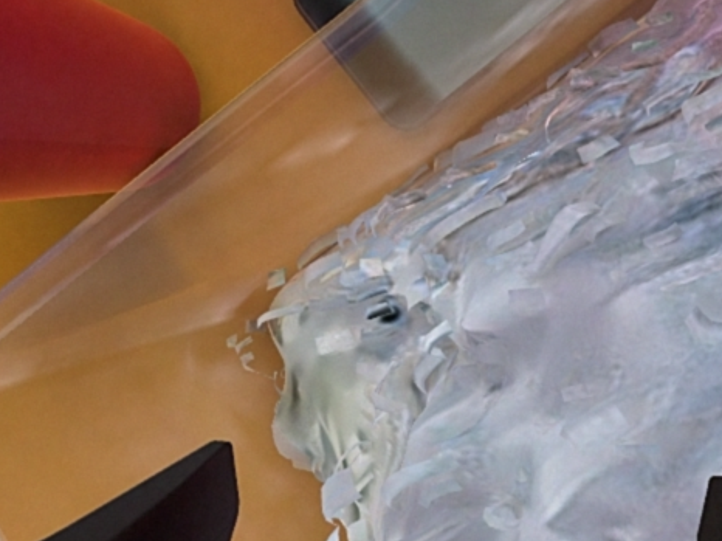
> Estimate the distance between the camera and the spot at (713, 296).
16 centimetres
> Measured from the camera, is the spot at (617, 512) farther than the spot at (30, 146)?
no
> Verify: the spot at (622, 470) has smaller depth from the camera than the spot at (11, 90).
yes
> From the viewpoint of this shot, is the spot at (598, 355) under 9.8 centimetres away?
no
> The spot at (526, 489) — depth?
16 centimetres
